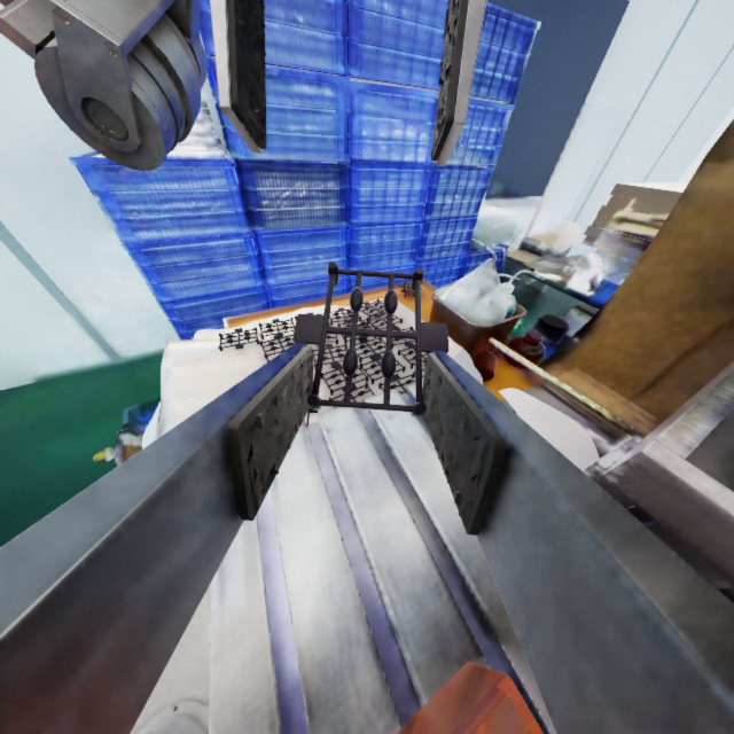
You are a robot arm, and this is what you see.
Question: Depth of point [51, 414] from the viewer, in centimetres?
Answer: around 122.4 centimetres

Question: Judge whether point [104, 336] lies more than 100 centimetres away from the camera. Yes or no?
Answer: yes

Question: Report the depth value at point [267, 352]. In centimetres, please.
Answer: around 42.4 centimetres

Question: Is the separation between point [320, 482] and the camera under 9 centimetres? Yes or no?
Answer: no

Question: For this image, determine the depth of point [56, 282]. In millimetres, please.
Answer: around 1164 millimetres

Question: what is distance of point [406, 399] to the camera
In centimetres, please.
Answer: around 18.4 centimetres

